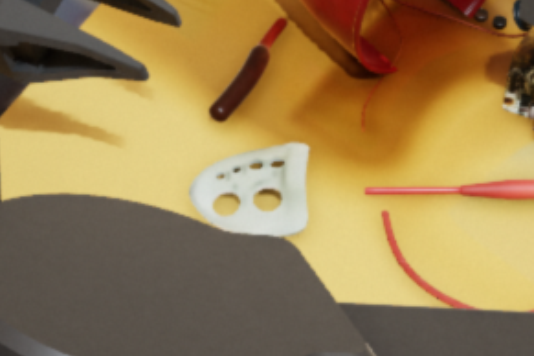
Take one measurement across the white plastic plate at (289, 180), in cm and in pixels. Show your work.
Real size ≈ 6.1 cm
Edge pixels: (189, 187), (306, 190)
Size in pixels = sqrt((306 - 189)^2 + (190 - 187)^2) = 117 px
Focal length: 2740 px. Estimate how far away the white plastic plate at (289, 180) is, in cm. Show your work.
Depth = focal length * real size / size in pixels = 2740 * 6.1 / 117 = 142.9 cm
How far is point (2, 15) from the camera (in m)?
1.31
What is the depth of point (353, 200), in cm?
142.4
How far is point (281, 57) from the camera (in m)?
1.50
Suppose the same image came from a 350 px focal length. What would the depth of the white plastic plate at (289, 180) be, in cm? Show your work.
Depth = focal length * real size / size in pixels = 350 * 6.1 / 117 = 18.2 cm
